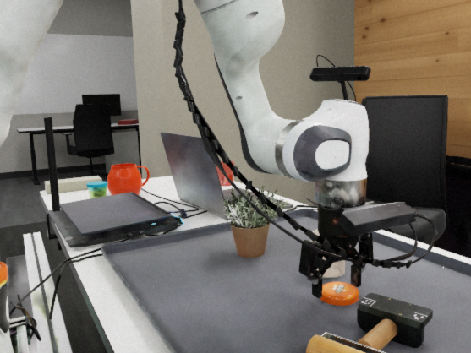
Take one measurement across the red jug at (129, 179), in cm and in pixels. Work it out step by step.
True size ≈ 16.0 cm
Edge pixels: (107, 179), (148, 179)
Apparent size = 148 − 107 = 41 px
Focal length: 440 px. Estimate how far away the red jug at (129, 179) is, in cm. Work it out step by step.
Distance from the camera = focal length × true size ÷ apparent size = 440 × 16.0 ÷ 41 = 171.7 cm
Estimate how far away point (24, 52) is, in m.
0.49
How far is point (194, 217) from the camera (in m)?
1.39
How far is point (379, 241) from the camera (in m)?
1.10
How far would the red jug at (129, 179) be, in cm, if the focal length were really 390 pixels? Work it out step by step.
Distance from the camera = focal length × true size ÷ apparent size = 390 × 16.0 ÷ 41 = 152.2 cm
